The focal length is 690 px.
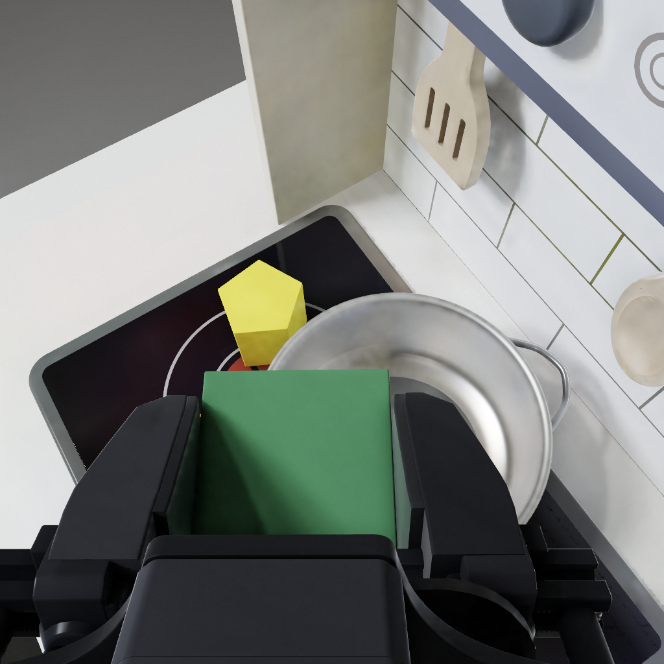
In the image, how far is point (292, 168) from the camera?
1.157 ft

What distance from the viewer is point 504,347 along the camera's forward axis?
29.2 centimetres

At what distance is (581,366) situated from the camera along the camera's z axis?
1.055ft

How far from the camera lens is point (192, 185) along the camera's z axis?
40.1cm

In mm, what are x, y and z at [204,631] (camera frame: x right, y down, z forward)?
(-12, 28, 64)

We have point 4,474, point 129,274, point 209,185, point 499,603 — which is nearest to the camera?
point 499,603

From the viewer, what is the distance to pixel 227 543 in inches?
2.93

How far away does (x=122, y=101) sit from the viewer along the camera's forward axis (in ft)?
3.833

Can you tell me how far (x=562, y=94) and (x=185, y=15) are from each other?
133.0 centimetres

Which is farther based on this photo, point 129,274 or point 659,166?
point 129,274

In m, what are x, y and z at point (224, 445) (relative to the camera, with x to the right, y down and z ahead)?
(-0.021, 0.023, 0.136)

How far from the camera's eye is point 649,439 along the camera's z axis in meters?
0.303

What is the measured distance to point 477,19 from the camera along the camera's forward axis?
3.47 inches

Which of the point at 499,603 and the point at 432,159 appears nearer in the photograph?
the point at 499,603

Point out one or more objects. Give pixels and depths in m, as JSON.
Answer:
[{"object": "wooden slotted spatula", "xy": [445, 98], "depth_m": 0.264}, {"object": "yellow block", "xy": [277, 306], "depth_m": 0.316}]

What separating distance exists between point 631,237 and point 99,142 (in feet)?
3.442

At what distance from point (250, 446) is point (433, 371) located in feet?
0.701

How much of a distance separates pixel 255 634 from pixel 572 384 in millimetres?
301
